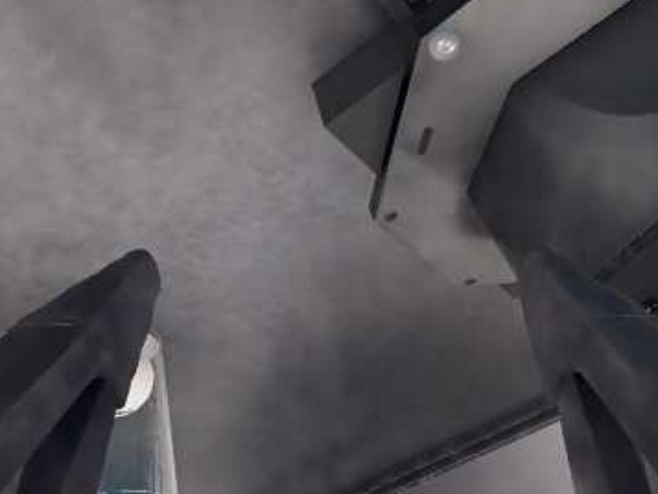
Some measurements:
Is the surface at (625, 286) or the surface at (34, 327) the nearer one? -> the surface at (34, 327)
Give the depth of the surface at (487, 152) relative to the camera. Report lengths in cm. -> 19.9 centimeters
Report the point-to-point distance between the surface at (35, 2) and the surface at (625, 286). Report lengths in cm. -> 20.9 centimeters
Range to the surface at (35, 2) (cm)? -> 17.5 centimeters
What depth does the camera see the surface at (325, 146) at (cm)? -> 24.7 centimeters
The surface at (489, 288) vs the surface at (17, 17): is the first one farther from the camera? Write 1 for yes and 0 for no. -> 1
How much distance lies between the surface at (325, 146) and the surface at (487, 152), point to point (cm)? -> 8.0 centimeters
